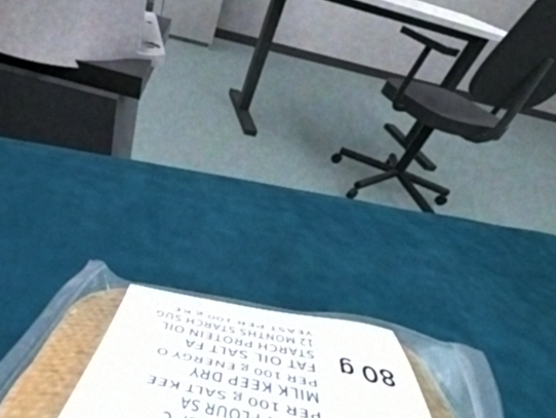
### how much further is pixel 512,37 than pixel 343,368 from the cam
My estimate is 149.4 cm.

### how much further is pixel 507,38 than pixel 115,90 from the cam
My estimate is 131.7 cm.

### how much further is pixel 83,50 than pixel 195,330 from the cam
My estimate is 18.3 cm.

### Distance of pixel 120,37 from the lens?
Roughly 28.4 cm.

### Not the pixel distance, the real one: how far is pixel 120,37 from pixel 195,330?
Roughly 27.6 cm in a straight line.

